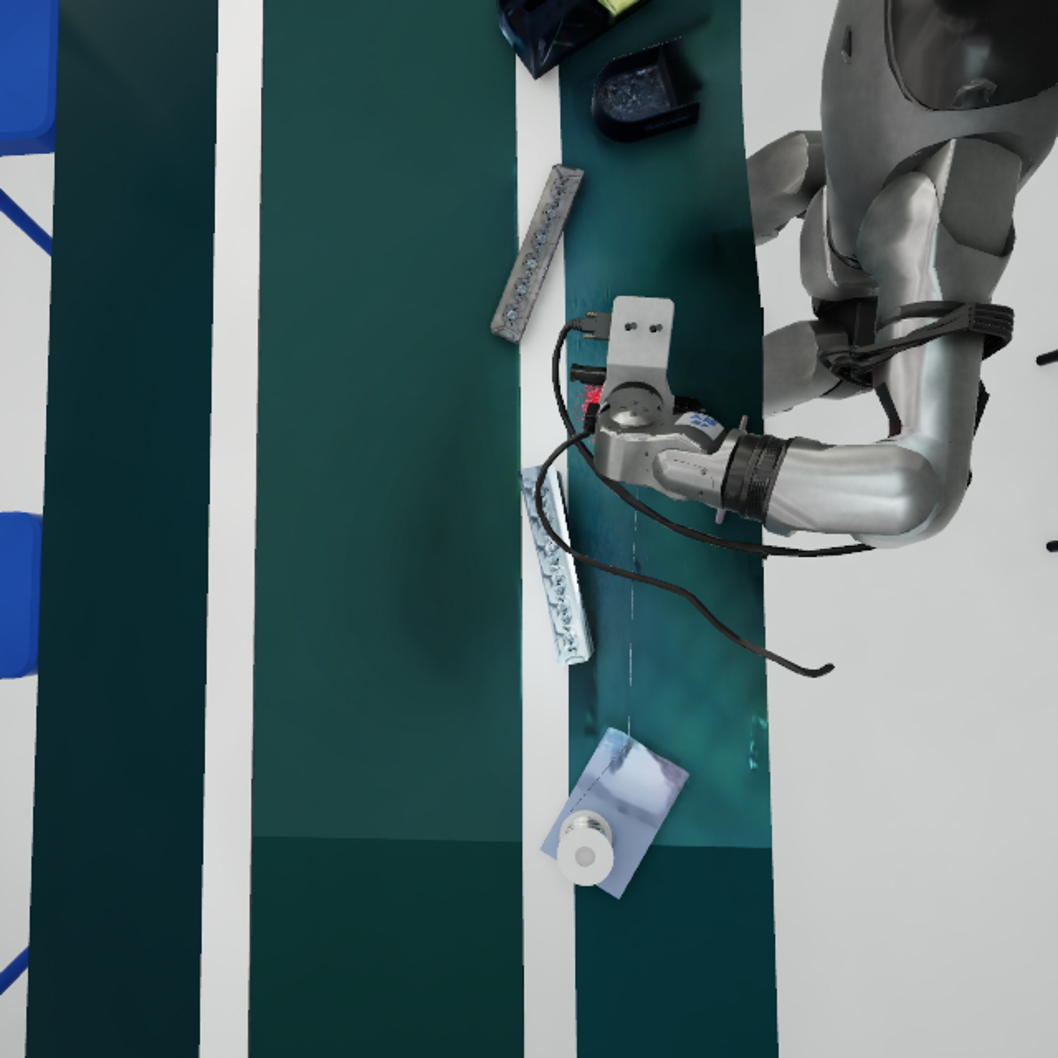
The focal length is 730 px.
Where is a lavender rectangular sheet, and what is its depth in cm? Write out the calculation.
Location: (642, 772)
Opposite edges: (573, 788), (654, 834)
Apparent size = √((654 − 573)² + (834 − 788)²) = 93 px
Real size ≈ 9.5 cm
Distance from the camera = focal length × real size / apparent size = 730 × 9.5 / 93 = 74.6 cm
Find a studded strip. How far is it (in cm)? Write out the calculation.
Location: (528, 280)
Opposite edges: (504, 336), (570, 167)
Apparent size = √((570 − 504)² + (336 − 167)²) = 181 px
Real size ≈ 20.1 cm
Distance from the camera = focal length × real size / apparent size = 730 × 20.1 / 181 = 81.1 cm
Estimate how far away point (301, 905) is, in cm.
79.4
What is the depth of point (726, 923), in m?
0.753
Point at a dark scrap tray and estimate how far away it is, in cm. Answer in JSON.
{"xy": [630, 100], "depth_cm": 81.4}
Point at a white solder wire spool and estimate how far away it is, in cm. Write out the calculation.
Location: (581, 857)
Opposite edges: (585, 810), (585, 885)
Apparent size = 885 − 810 = 75 px
Real size ≈ 7.6 cm
Distance from the camera = focal length × real size / apparent size = 730 × 7.6 / 75 = 74.0 cm
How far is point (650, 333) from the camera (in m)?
0.591
